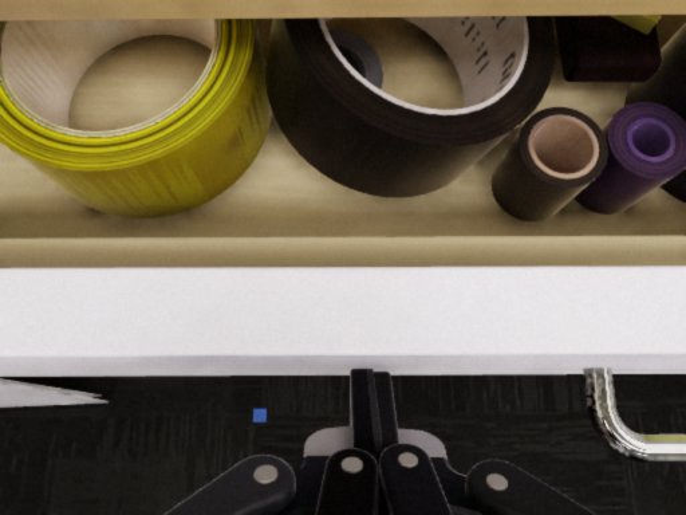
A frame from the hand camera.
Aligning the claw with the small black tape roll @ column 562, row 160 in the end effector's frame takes 8.3 cm right and 6.1 cm up.
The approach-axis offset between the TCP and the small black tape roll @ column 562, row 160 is 7.7 cm.
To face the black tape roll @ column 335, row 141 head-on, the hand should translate 1.1 cm left and 7.2 cm up.
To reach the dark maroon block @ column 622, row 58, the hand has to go right.
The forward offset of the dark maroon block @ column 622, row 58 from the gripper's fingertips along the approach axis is 7.4 cm.
